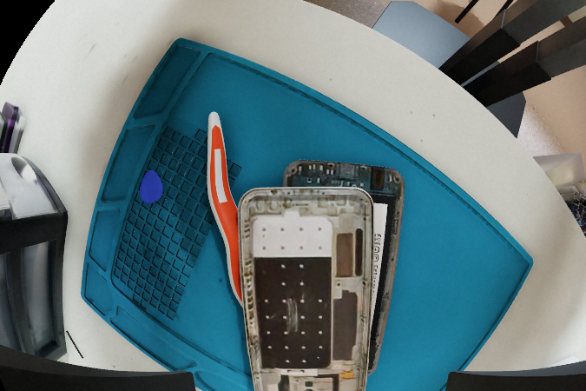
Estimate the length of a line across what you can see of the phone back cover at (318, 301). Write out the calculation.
Actual size ≈ 7.2 cm
Opposite edges: (242, 301), (372, 301)
Apparent size = 372 − 242 = 130 px
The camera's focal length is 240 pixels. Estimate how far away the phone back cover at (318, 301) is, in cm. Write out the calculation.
Depth = focal length × actual size / apparent size = 240 × 7.2 / 130 = 13.3 cm
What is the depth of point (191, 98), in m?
0.122
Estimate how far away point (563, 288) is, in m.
0.156
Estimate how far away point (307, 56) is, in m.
0.122
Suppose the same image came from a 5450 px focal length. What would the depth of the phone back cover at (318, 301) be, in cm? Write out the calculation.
Depth = focal length × actual size / apparent size = 5450 × 7.2 / 130 = 301.8 cm
